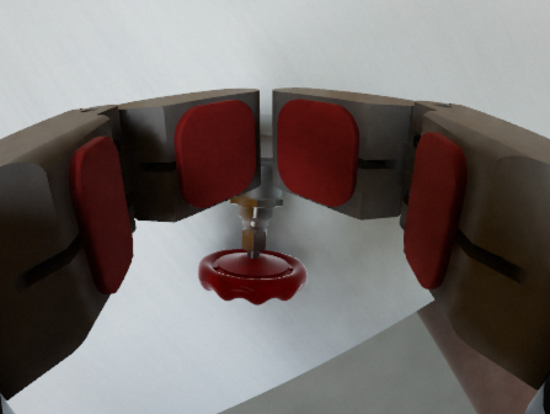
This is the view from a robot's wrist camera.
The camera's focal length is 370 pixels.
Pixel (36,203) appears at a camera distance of five centimetres.
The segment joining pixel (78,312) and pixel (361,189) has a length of eight centimetres.
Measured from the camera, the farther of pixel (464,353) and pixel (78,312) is pixel (464,353).
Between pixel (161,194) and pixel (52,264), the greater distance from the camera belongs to pixel (161,194).
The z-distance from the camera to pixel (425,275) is seven centimetres.
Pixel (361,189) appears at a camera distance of ten centimetres.
